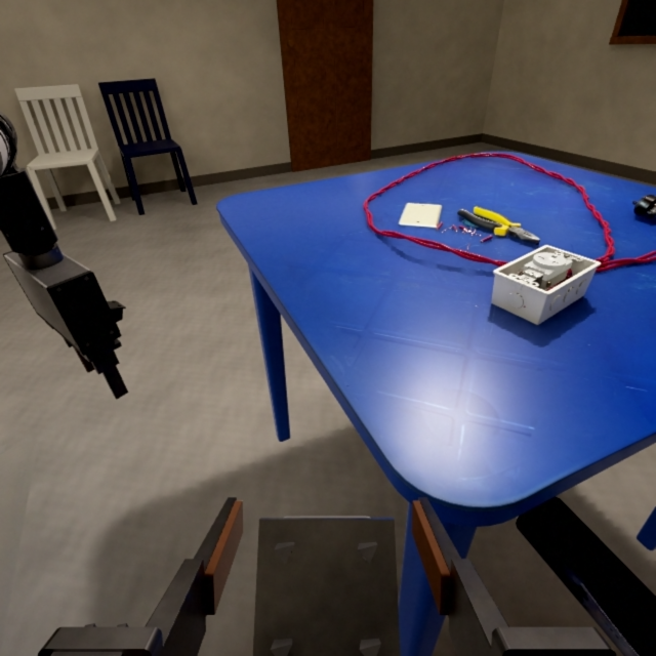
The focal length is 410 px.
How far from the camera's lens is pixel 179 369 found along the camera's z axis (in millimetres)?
1582

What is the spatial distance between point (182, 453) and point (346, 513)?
53.9 centimetres

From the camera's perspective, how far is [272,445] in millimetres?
1265

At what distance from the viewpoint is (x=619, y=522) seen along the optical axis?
3.362 feet

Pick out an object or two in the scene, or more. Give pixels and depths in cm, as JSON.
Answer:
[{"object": "black plug", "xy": [644, 207], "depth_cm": 68.0}, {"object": "cream cover plate", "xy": [432, 213], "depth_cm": 74.7}, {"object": "white socket", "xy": [543, 269], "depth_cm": 46.2}, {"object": "white outlet box", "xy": [540, 306], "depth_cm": 44.3}, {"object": "red twisted wires", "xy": [617, 263], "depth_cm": 55.8}]

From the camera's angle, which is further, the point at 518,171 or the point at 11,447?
the point at 11,447

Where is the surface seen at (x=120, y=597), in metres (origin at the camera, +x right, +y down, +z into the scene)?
(-0.476, 0.617, 0.932)

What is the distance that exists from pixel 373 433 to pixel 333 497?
857 mm

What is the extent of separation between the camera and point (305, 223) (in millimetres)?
741

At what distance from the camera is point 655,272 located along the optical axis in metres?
0.544

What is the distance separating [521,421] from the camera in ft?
1.136

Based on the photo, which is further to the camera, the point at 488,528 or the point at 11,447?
the point at 11,447

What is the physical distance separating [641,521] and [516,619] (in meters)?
0.441

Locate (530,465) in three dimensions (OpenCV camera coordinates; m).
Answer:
(0.155, 0.105, 0.311)

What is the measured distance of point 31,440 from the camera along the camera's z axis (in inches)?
52.08

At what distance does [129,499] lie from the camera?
113.3cm

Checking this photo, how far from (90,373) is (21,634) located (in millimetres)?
895

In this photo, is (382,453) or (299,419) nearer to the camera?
(382,453)
